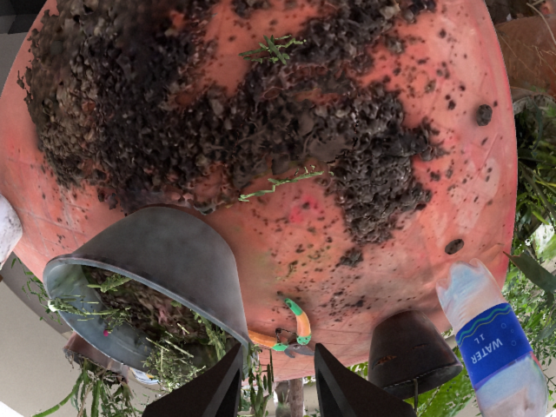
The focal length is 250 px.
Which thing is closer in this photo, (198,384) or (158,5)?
(198,384)

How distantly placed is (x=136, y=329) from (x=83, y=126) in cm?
25.3

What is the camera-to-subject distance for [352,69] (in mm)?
168

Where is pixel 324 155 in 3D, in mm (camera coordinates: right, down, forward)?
(39, -44, 203)

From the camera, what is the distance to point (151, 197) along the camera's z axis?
0.227 m

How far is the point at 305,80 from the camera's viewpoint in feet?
0.570

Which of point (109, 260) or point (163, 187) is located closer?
point (109, 260)

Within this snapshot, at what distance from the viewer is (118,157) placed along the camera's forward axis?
201mm

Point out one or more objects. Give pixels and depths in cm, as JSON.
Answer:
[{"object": "grey plant pot", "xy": [162, 258], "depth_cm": 16.1}, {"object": "soil clod", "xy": [483, 113], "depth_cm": 16.4}]

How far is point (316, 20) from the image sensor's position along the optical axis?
5.82 inches

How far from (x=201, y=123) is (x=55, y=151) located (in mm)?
183

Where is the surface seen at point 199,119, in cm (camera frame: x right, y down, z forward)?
(-6.3, -7.1, 18.5)

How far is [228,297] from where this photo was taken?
188mm

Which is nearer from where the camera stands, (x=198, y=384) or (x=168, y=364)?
(x=198, y=384)

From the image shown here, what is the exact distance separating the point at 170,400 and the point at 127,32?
236 millimetres

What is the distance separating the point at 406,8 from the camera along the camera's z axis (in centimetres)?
13.5

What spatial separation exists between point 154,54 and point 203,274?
0.582 ft

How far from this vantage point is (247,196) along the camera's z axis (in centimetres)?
22.6
